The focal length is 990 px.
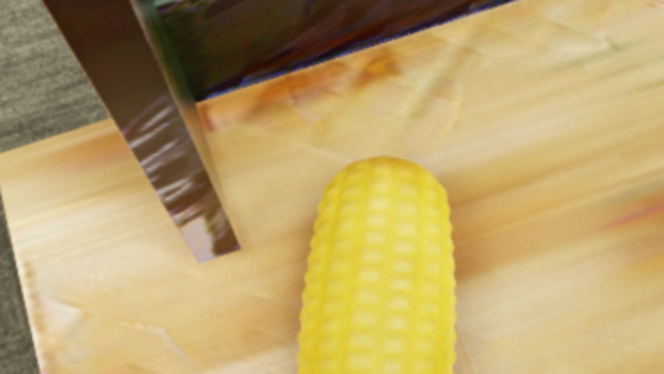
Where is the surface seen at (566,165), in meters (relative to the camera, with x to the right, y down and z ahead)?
(0.062, -0.006, 0.260)

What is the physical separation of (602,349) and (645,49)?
0.285 feet

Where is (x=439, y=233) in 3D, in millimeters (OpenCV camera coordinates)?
(25, 11, 228)

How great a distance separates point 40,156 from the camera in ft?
0.89

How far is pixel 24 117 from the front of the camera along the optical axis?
92.8cm

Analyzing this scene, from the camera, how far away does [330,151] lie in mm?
267

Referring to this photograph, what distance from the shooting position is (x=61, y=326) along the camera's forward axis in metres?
0.25

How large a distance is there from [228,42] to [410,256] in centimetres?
7.6

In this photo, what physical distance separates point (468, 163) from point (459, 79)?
0.084 feet

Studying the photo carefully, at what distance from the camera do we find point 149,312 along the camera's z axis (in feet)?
0.83

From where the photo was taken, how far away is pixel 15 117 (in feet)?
3.04

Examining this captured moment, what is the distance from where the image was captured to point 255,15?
248 millimetres

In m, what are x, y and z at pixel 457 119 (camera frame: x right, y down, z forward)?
(0.034, -0.018, 0.268)

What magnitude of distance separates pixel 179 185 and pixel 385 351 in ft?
0.19

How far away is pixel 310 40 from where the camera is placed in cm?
26.6

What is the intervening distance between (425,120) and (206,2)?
0.223 ft

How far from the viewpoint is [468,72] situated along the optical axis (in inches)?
10.76

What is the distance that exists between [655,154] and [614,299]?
0.04m
